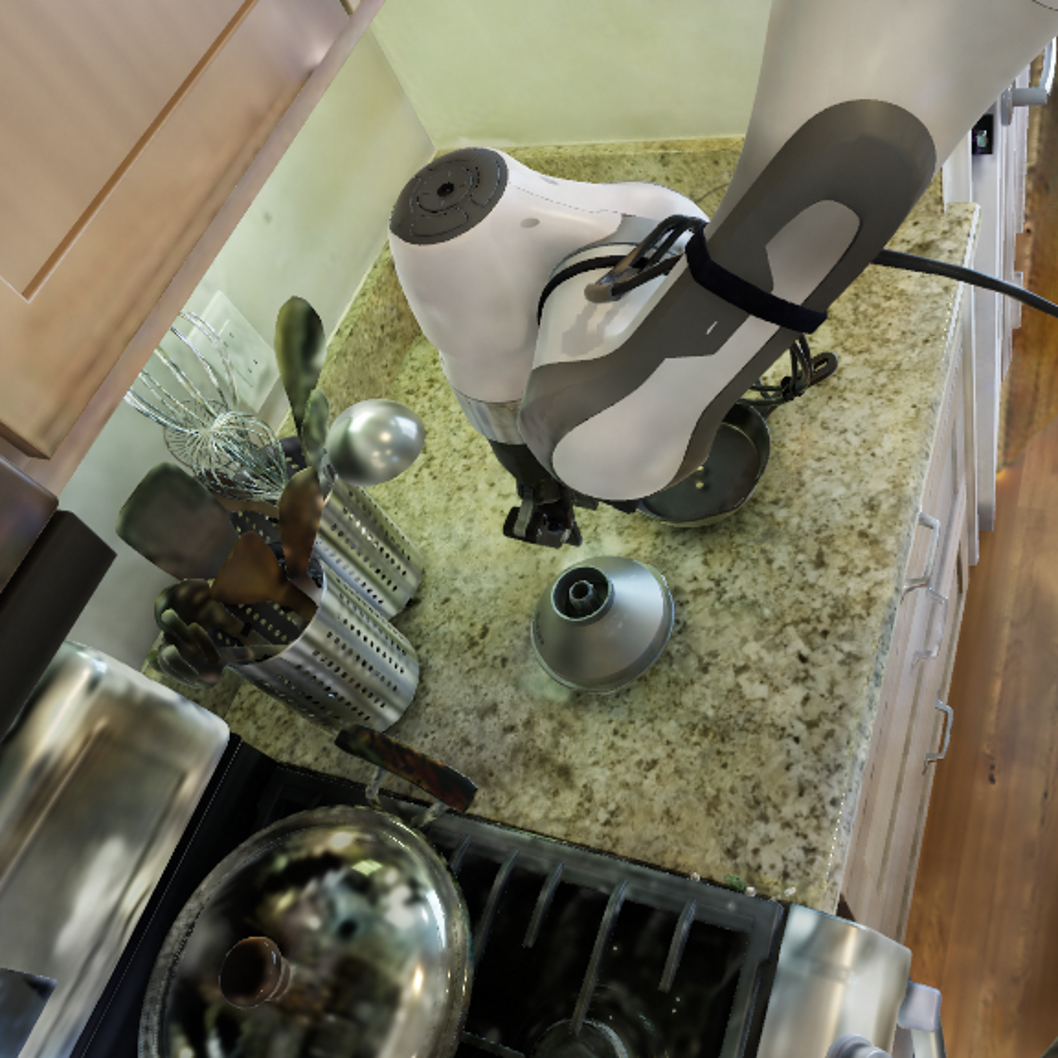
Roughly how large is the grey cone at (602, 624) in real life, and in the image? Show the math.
True size ≈ 13.2 cm
Edges: (531, 624), (674, 624)
Apparent size = 674 − 531 = 143 px
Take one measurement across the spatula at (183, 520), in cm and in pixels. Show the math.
True size ≈ 7.3 cm
Edges: (152, 563), (207, 490)
Apparent size = √((207 − 152)² + (563 − 490)²) = 91 px
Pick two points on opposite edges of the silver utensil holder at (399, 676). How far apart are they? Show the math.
True size ≈ 11.6 cm
Edges: (274, 699), (366, 600)
Apparent size = √((366 − 274)² + (699 − 600)²) = 135 px
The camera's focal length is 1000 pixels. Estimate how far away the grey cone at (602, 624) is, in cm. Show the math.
Distance from the camera = focal length × true size ÷ apparent size = 1000 × 13.2 ÷ 143 = 92.3 cm
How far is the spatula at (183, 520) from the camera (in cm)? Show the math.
Distance from the camera = focal length × true size ÷ apparent size = 1000 × 7.3 ÷ 91 = 80.2 cm
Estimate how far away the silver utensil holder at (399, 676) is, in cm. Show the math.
Distance from the camera = focal length × true size ÷ apparent size = 1000 × 11.6 ÷ 135 = 85.9 cm
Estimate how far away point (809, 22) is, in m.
0.37
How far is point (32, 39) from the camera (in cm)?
47.8
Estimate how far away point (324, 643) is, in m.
0.84
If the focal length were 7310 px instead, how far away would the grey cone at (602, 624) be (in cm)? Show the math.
Distance from the camera = focal length × true size ÷ apparent size = 7310 × 13.2 ÷ 143 = 674.8 cm
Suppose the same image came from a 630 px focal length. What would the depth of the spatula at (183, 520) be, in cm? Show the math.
Distance from the camera = focal length × true size ÷ apparent size = 630 × 7.3 ÷ 91 = 50.5 cm
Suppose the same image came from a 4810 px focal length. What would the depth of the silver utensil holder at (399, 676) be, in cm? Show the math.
Distance from the camera = focal length × true size ÷ apparent size = 4810 × 11.6 ÷ 135 = 413.3 cm
